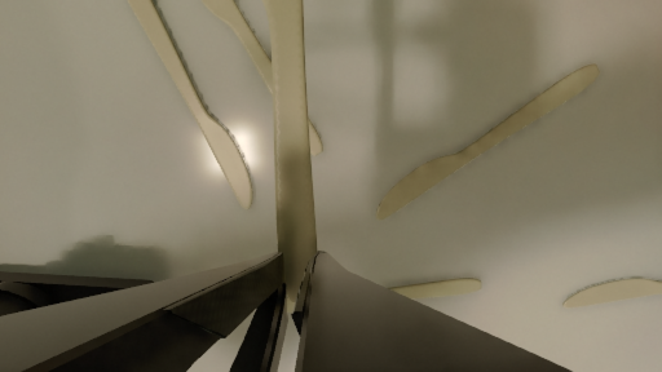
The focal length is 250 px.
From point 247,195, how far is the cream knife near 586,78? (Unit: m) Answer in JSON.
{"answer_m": 0.22}

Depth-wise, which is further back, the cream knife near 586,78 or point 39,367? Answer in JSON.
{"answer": "cream knife near 586,78"}

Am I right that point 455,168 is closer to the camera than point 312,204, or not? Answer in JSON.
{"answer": false}

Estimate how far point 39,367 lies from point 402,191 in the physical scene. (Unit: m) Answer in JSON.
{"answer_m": 0.17}

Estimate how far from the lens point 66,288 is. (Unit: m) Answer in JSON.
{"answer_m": 0.17}

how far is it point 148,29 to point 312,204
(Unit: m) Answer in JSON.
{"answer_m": 0.16}

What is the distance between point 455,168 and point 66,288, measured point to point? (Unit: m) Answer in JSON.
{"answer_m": 0.28}

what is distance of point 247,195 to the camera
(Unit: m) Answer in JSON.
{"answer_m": 0.17}

